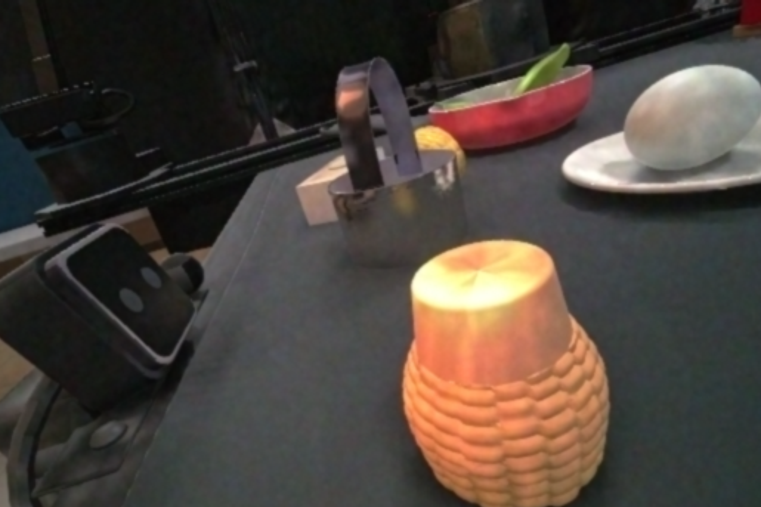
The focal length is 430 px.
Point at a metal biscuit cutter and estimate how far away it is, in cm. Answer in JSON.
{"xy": [415, 184], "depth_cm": 15.5}
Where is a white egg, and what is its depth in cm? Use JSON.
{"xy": [699, 118], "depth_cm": 15.3}
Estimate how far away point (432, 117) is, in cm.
31.1
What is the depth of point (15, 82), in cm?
113.7
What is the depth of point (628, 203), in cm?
16.7
